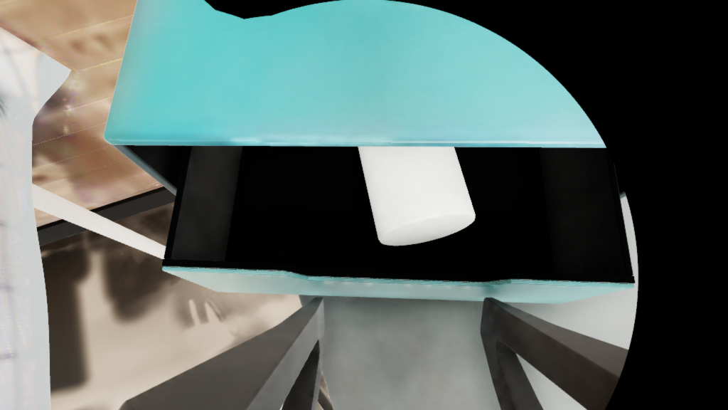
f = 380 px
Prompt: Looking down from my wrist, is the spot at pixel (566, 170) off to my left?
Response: nope

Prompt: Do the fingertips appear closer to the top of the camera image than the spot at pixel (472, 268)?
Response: nope

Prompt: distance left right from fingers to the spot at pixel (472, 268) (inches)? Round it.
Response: 1 inch right

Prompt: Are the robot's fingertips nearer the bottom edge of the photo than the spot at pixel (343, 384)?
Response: nope

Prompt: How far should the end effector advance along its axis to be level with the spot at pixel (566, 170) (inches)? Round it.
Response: 1 inch

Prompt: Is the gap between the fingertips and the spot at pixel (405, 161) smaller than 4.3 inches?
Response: yep

